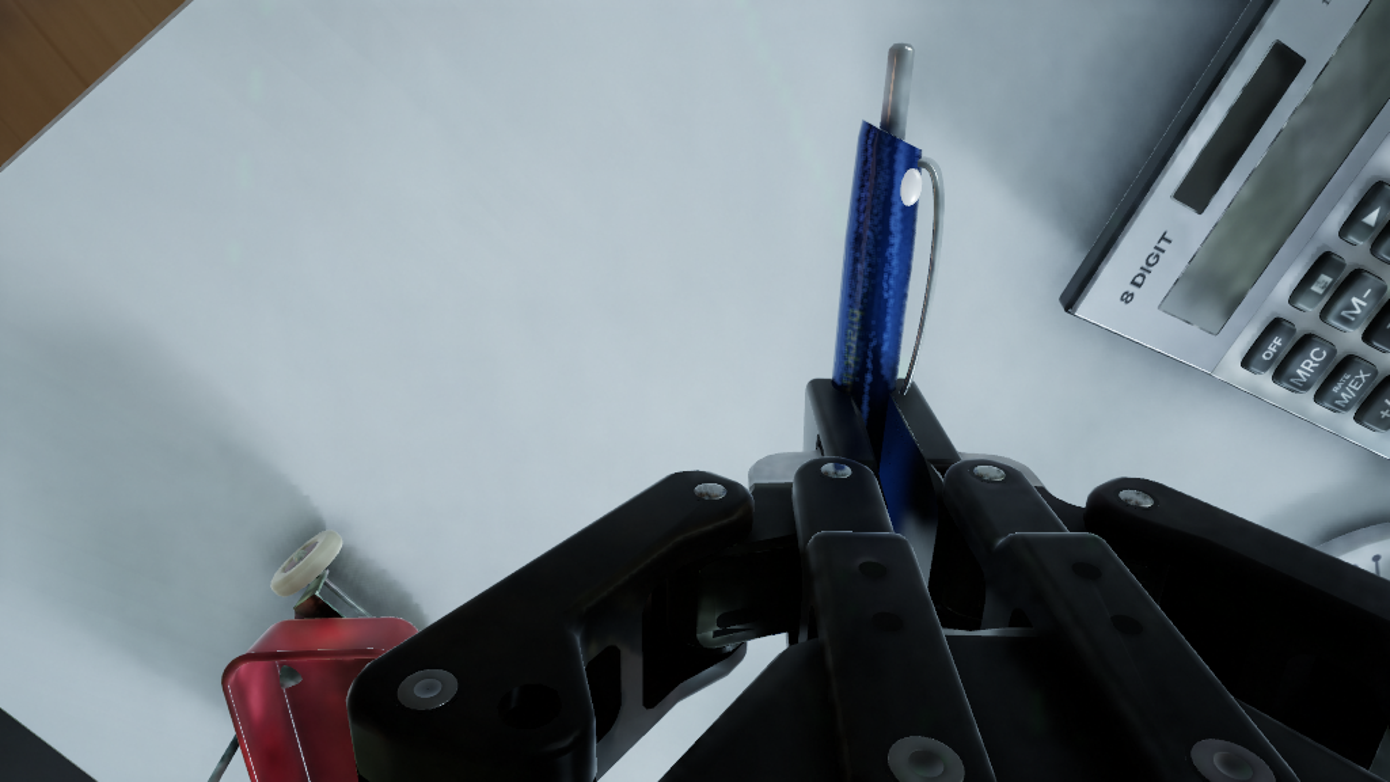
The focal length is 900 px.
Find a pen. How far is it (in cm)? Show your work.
Position in the image: (899, 181)
Endpoints: (843, 252), (939, 262)
Apparent size = √((939 − 843)² + (262 − 252)²) = 97 px
Actual size ≈ 1.6 cm
Distance = focal length × actual size ÷ apparent size = 900 × 1.6 ÷ 97 = 14.8 cm
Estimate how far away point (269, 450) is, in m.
0.246
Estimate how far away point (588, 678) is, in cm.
11.1
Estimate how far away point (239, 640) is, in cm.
27.0
